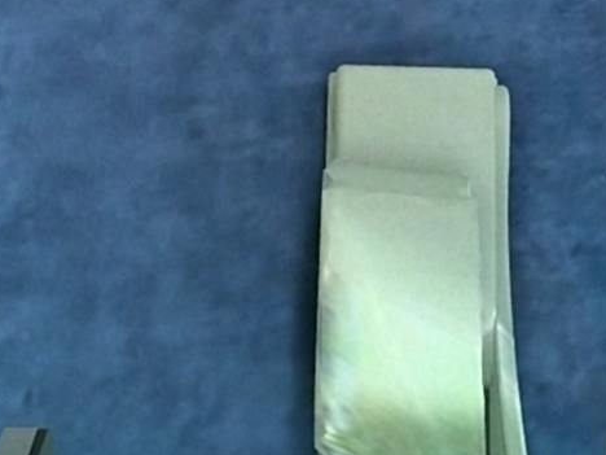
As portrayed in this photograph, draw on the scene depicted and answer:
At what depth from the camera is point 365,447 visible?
1.036 ft

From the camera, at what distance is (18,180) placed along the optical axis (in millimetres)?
373

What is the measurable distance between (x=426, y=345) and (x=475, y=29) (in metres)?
0.105

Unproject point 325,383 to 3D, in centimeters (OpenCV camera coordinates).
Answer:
(0.5, 3.6, 32.0)

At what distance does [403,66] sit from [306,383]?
91 mm

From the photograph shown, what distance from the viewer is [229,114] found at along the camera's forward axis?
37.7 cm

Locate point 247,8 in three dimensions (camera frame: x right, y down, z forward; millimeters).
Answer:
(-15, -61, 384)

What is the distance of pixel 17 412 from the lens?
36.0 cm

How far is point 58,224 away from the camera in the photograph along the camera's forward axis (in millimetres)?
371

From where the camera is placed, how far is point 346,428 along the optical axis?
31.7 centimetres

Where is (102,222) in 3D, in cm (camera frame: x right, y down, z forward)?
(-5.4, -0.1, 37.1)

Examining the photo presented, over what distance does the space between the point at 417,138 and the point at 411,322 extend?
0.059 m

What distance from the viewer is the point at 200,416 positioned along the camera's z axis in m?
0.360

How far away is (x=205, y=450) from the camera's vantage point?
1.174ft

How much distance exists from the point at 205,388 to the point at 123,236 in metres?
0.046

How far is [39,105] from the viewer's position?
0.378 m

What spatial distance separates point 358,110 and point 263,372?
73 mm
